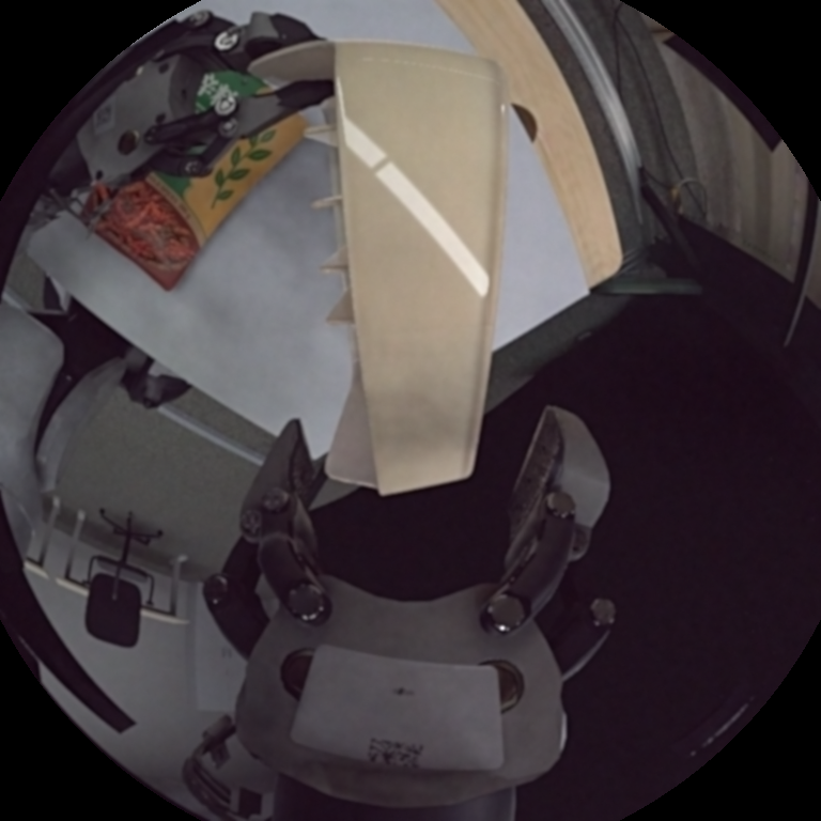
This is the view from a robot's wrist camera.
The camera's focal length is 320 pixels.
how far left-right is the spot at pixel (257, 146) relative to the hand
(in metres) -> Left by 0.147 m
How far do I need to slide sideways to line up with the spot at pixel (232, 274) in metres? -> Left by 0.203 m
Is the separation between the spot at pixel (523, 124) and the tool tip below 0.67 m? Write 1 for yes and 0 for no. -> 1
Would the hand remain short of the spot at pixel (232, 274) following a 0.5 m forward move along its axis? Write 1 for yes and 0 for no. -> 0
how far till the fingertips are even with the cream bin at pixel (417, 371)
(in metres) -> 0.006 m
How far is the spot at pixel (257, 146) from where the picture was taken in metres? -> 0.185 m
